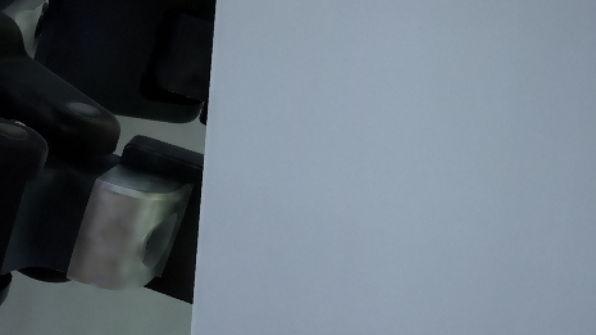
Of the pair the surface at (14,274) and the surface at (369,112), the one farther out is the surface at (14,274).
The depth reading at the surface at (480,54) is 33.5 cm.
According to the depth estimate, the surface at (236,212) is 35.0 cm from the camera.
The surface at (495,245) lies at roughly 34.1 cm from the camera.
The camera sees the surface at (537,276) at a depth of 34.1 cm.
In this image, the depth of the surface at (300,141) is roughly 34.4 cm.
